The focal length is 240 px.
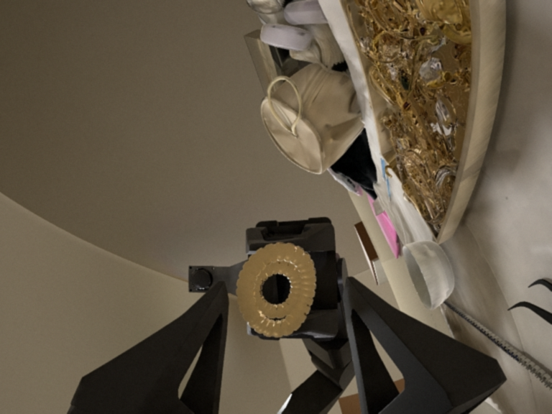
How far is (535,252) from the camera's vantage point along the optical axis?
2.79 inches

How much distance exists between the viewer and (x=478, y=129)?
77 millimetres

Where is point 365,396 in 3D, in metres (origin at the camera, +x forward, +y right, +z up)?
(0.069, 0.035, -0.073)

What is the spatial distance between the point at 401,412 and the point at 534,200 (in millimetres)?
105

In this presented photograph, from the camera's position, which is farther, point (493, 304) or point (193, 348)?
point (493, 304)

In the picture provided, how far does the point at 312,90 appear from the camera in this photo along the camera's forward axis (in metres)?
0.303

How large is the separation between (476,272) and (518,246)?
80mm

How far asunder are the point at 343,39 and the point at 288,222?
194mm

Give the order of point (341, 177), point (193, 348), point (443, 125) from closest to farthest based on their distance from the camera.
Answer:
point (193, 348) < point (443, 125) < point (341, 177)

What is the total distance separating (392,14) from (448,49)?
0.040 meters

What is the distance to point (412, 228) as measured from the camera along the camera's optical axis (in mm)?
323

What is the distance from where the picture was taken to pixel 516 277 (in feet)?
0.300

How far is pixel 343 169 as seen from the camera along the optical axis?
46.4 cm

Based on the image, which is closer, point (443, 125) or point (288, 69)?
point (443, 125)

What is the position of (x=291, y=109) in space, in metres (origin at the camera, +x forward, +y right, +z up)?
(0.302, 0.020, 0.129)

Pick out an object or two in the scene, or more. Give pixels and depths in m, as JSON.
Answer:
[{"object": "ribbed gold jewellery", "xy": [252, 269], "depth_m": 0.100}, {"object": "white bowl", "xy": [422, 259], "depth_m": 0.212}, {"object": "cream jewellery tray", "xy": [484, 114], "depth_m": 0.071}, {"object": "black curved tweezers", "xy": [522, 305], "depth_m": 0.068}, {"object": "pale lavender block", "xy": [287, 40], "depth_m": 0.262}, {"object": "round beige bag", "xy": [306, 103], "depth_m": 0.304}]

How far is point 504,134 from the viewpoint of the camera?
73 millimetres

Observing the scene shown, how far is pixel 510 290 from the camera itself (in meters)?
0.100
